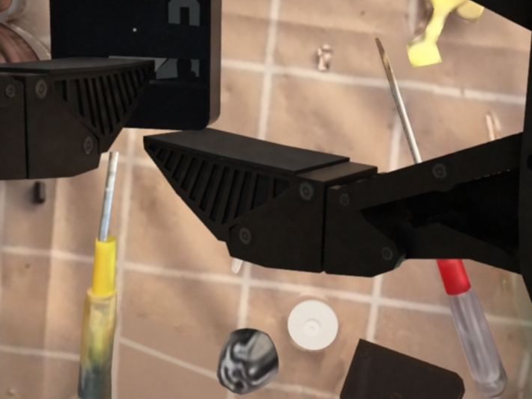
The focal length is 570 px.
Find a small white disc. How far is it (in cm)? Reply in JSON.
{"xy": [308, 319], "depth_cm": 21.7}
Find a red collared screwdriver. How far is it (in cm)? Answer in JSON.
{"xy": [467, 303], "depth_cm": 20.2}
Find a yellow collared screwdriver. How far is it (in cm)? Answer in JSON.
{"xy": [103, 269], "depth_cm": 21.0}
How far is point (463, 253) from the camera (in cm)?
12.3
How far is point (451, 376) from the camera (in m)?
0.212
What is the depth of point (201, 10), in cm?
20.8
